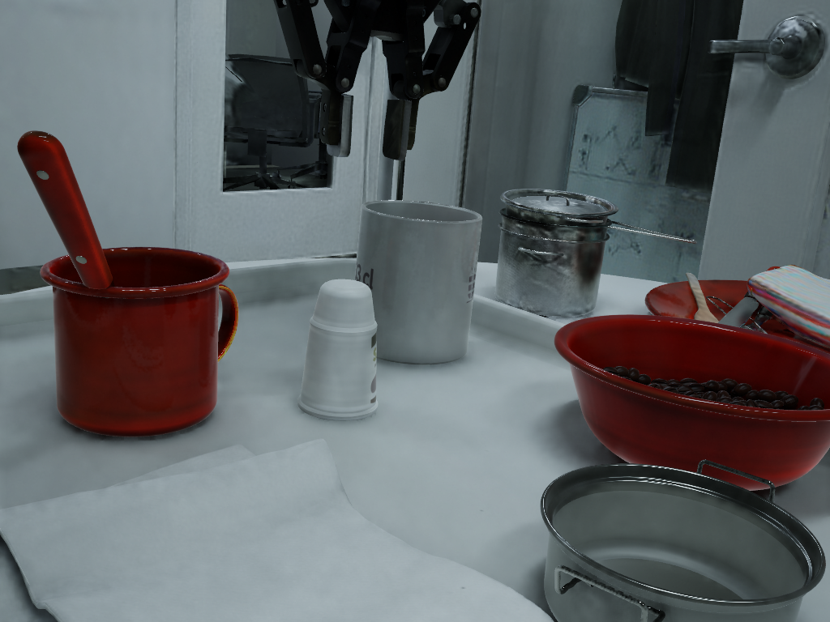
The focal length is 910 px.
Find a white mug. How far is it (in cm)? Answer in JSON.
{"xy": [418, 290], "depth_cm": 58.2}
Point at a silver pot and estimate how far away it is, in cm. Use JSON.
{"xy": [736, 572], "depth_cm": 36.5}
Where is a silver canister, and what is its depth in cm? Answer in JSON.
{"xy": [521, 278], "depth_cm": 75.7}
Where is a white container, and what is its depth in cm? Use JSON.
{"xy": [326, 388], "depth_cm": 49.1}
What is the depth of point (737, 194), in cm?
145.9
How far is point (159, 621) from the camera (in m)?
0.273
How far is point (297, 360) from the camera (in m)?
0.584
